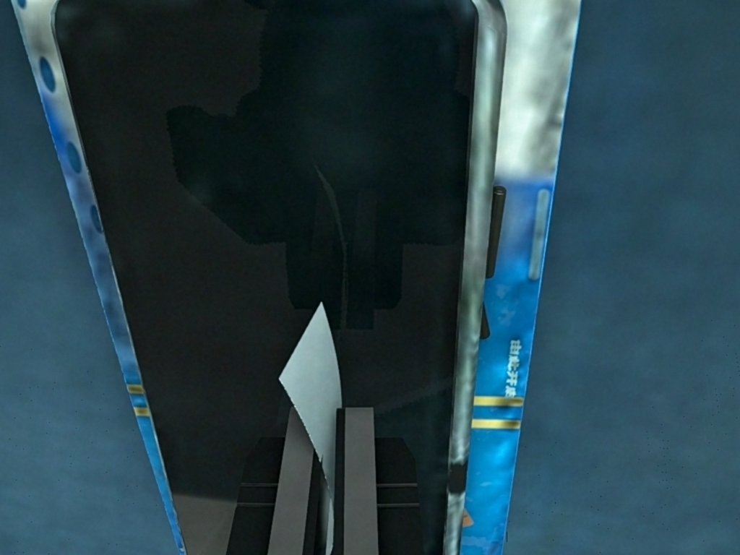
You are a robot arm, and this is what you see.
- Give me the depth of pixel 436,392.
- 16.2 cm.
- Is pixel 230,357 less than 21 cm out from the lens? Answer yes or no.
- Yes.
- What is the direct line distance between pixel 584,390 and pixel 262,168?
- 14.6 cm.
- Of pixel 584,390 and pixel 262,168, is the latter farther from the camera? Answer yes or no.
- No.
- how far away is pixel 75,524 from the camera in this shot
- 27.1 cm.
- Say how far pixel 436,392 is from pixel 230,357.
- 4.6 cm.
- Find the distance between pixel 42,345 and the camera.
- 22.3 cm.
